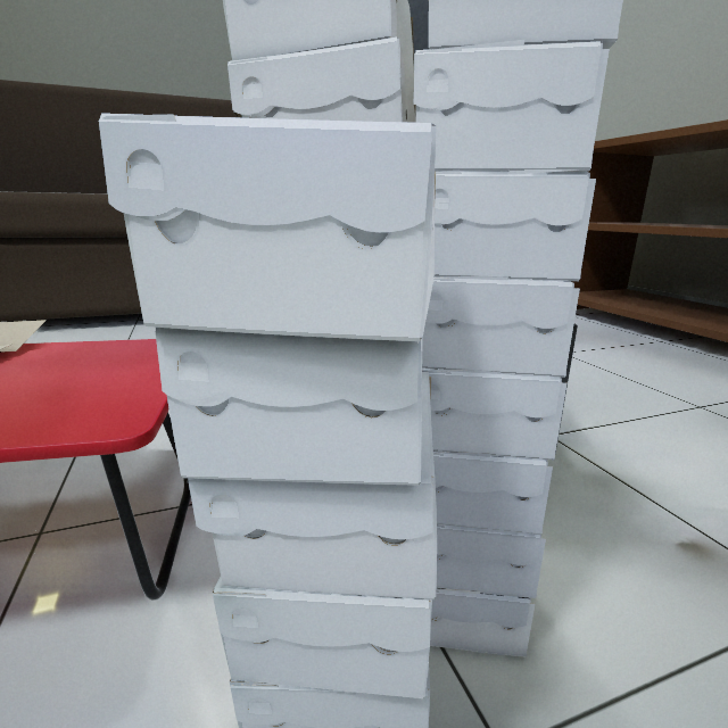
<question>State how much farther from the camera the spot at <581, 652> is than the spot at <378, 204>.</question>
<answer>279 millimeters</answer>
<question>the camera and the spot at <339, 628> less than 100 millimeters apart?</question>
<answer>No</answer>
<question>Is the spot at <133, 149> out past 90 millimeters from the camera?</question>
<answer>Yes</answer>
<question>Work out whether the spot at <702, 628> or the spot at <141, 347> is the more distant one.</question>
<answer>The spot at <141, 347></answer>
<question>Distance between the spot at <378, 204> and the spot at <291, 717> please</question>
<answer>284 millimeters</answer>
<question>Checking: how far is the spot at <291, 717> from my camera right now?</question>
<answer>260 millimeters</answer>
